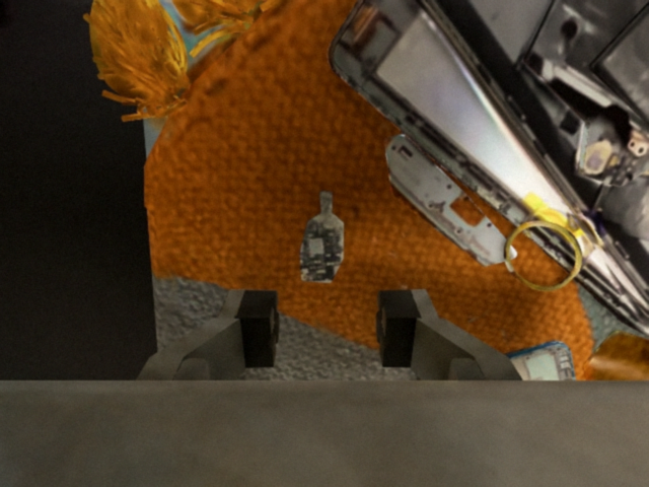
- What translation, sideways and vertical only, points the jaws at the small circuit board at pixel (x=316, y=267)?
- left 0.004 m and up 0.000 m
- Suppose you drive the end effector forward by 0.036 m. Would you still come up short of the small circuit board?
- no
- how far sideways is the light grey bracket from the tool tip
- right 0.040 m
- How far must the arm move sideways so the gripper is aligned with the yellow rubber band?
- right 0.087 m
- Report the distance the spot at pixel (x=541, y=66) lies ahead of the fingertips along the gripper's heading.
- approximately 0.016 m
